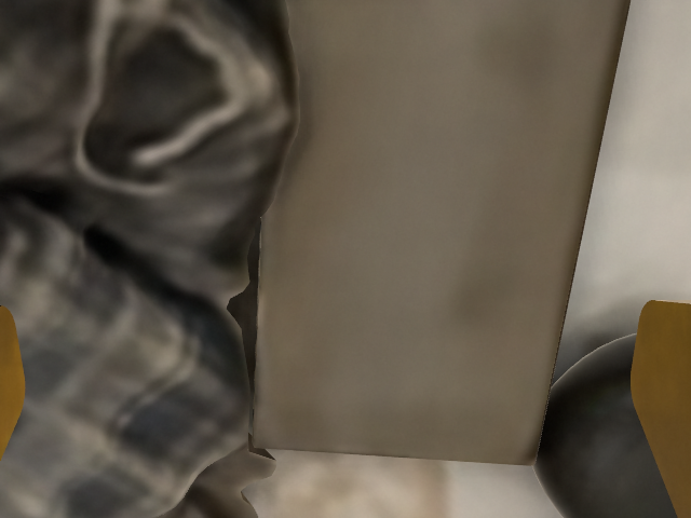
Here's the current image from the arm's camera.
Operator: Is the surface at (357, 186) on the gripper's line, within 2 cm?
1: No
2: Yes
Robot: 2
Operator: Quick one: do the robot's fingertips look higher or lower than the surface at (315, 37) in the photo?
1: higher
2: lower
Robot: 2
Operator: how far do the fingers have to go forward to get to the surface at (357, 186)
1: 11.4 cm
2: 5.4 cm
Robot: 2
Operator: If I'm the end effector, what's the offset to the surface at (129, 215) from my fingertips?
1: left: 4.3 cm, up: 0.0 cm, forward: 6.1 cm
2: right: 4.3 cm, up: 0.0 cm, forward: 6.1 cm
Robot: 1
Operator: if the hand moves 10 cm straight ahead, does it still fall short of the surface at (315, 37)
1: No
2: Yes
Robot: 1
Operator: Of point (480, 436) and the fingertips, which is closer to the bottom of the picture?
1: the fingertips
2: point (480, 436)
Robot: 2
